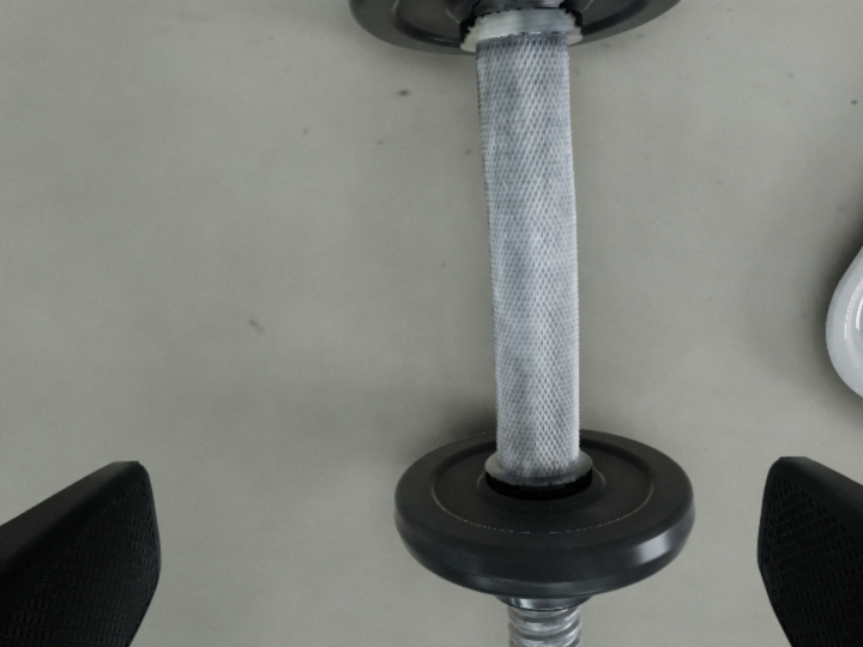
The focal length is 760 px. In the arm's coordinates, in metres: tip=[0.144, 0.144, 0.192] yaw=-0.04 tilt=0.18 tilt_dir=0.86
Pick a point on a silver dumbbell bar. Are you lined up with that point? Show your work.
Silver dumbbell bar: at (518, 182)
Going straight down, the gripper lands at: (408, 327)
Offset right in the image: about 0.027 m
Offset up in the image: about 0.051 m
Image right, in the arm's axes = (cos(yaw), sin(yaw)) = (cos(-0.04), sin(-0.04)) = (0.999, -0.040)
Image up, in the arm's axes = (-sin(yaw), cos(yaw)) = (0.040, 0.999)
Move = offset right * image right + offset up * image up = 0.027 * (0.999, -0.040) + 0.051 * (0.040, 0.999) = (0.029, 0.050) m
Target = tip + move = (0.144, 0.144) + (0.029, 0.050) = (0.173, 0.194) m
Distance to move = sqrt(0.029^2 + 0.050^2) = 0.058 m
Lined up (within 0.02 m)? 0.058 >= 0.02, so no
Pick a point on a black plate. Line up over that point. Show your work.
Black plate: at (593, 556)
Going straight down, the gripper lands at: (408, 327)
Offset right in the image: about 0.042 m
Offset up in the image: about -0.042 m
Image right, in the arm's axes = (cos(yaw), sin(yaw)) = (cos(-0.04), sin(-0.04)) = (0.999, -0.040)
Image up, in the arm's axes = (-sin(yaw), cos(yaw)) = (0.040, 0.999)
Move = offset right * image right + offset up * image up = 0.042 * (0.999, -0.040) + (-0.042) * (0.040, 0.999) = (0.040, -0.044) m
Target = tip + move = (0.144, 0.144) + (0.040, -0.044) = (0.184, 0.100) m
Distance to move = sqrt(0.040^2 + (-0.044)^2) = 0.059 m
Already lined up (within 0.02 m)? 0.059 >= 0.02, so no
